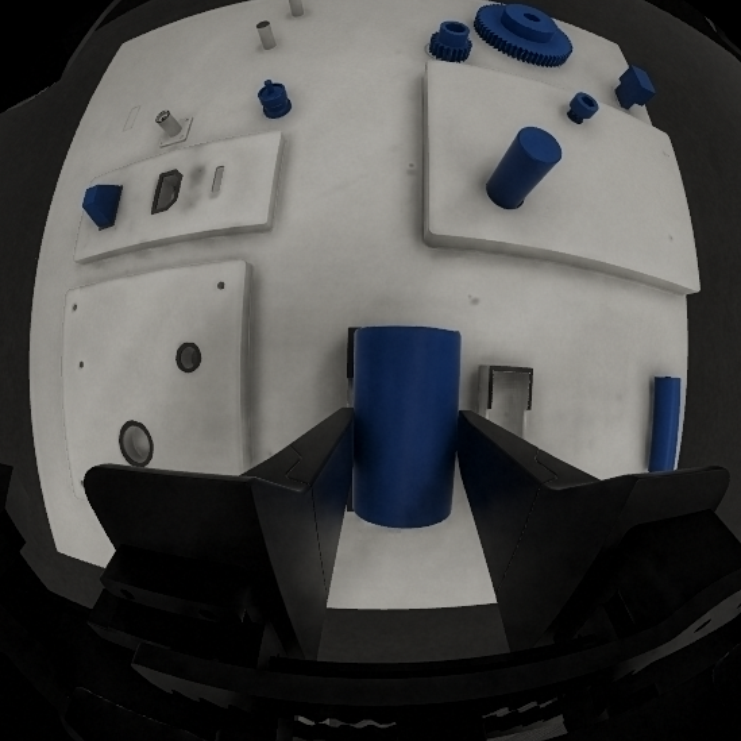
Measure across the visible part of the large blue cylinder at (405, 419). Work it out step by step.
True size ≈ 5.8 cm
Endpoints: (403, 528), (408, 325)
Size in pixels = √((408 - 403)² + (528 - 325)²) = 203 px
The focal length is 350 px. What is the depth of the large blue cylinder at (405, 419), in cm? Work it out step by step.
Distance from the camera = focal length × true size / size in pixels = 350 × 5.8 / 203 = 10.0 cm
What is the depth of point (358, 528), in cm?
14.6
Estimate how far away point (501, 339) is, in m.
0.139
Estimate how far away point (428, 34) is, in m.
0.113
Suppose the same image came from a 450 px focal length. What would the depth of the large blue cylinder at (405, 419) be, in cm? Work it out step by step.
Distance from the camera = focal length × true size / size in pixels = 450 × 5.8 / 203 = 12.9 cm
